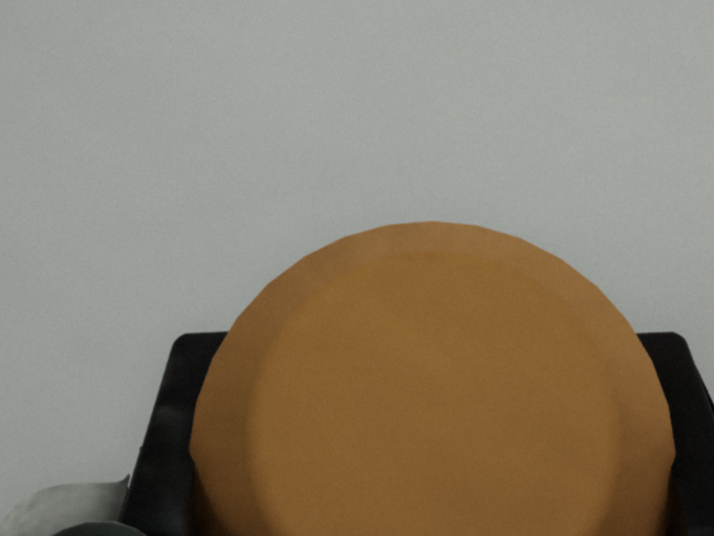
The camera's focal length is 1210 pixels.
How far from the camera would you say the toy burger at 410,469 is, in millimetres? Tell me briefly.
Depth: 109 mm.

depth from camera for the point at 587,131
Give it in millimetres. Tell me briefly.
Approximately 229 mm.

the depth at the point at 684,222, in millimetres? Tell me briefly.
Depth: 222 mm.

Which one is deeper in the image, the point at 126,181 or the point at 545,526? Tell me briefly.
Farther: the point at 126,181

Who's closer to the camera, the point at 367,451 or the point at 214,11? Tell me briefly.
The nearer one is the point at 367,451.

